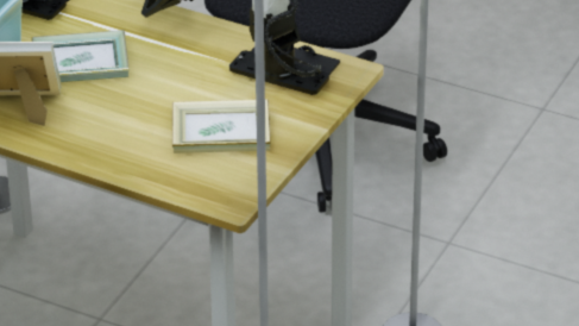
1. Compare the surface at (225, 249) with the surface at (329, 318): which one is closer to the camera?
That would be the surface at (225, 249).
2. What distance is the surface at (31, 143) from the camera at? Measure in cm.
It's roughly 448 cm from the lens.
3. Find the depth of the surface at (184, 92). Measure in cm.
Estimated at 461 cm.
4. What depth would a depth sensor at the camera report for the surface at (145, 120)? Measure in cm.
The surface at (145, 120) sits about 454 cm away.
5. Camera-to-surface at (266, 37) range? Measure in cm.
The depth is 452 cm.
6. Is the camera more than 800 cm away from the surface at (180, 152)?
no
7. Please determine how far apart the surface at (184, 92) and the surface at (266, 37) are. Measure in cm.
Around 22 cm, point to point.
